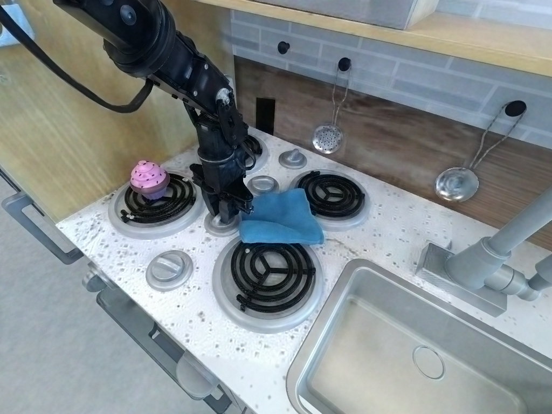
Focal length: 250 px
Which is at less depth: the metal ladle @ (455, 188) or the hanging metal strainer spoon @ (318, 129)?
the metal ladle
Estimate the distance between the camera and the panel knob @ (187, 379). No need to be exact.
approximately 27 centimeters
Give me the depth of the pink cupcake @ (149, 183). No need to be exact.
approximately 33 centimeters
Which is at a greater distance from the camera, the blue cloth @ (284, 210) or the tap spout @ (529, 222)?
the blue cloth
Depth estimate for the stove knob @ (216, 223), please. No need to be exact.
approximately 34 centimeters
Pixel (269, 409) or pixel (92, 409): which one is farther away from the camera?
pixel (92, 409)
